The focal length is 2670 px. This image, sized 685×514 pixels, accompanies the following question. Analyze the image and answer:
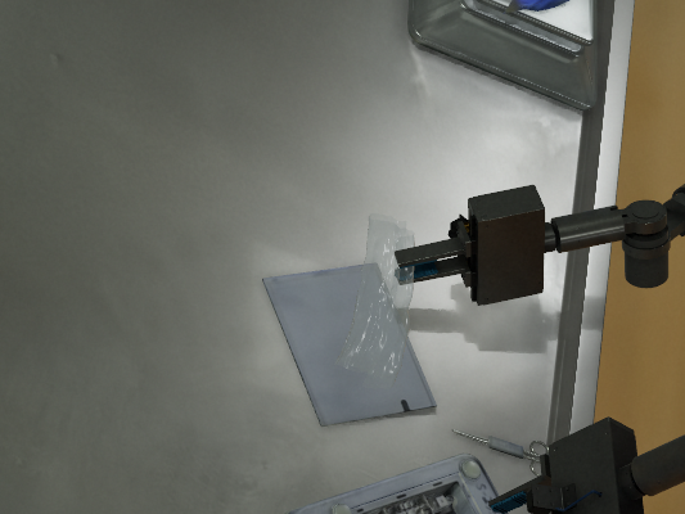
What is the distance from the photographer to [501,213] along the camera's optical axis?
314.3 centimetres

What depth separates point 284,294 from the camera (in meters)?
3.220

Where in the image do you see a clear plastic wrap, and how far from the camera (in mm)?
[384, 338], 3095 mm

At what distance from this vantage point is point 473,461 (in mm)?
3068

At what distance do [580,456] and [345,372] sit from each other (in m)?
0.489

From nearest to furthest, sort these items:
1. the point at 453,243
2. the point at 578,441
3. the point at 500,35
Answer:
the point at 578,441 → the point at 453,243 → the point at 500,35

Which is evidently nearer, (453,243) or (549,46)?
(453,243)

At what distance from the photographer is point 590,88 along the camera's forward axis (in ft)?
11.904

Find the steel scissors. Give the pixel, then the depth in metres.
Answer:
[509, 446], 3.272 metres

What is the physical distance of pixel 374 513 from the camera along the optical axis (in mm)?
2987

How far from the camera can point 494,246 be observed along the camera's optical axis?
10.400 feet

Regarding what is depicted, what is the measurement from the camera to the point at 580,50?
11.734 ft

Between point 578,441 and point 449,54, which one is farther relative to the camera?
point 449,54

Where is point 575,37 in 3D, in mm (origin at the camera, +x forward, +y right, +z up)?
(3541, 308, 290)

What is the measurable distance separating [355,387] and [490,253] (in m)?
0.227

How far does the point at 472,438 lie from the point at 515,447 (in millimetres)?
62

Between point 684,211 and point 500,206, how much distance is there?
261mm

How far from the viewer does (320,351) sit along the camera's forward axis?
3.200 metres

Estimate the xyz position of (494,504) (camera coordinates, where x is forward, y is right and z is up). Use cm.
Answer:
(286.3, 16.2, -26.5)
